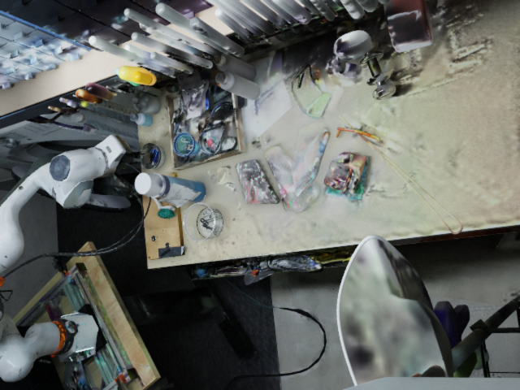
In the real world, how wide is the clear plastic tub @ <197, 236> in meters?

0.12 metres

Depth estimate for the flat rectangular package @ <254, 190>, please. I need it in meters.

Close to 1.54 metres.

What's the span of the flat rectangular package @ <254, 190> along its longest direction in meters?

That's around 0.14 metres.

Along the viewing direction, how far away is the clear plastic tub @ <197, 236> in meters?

Looks like 1.61 metres.

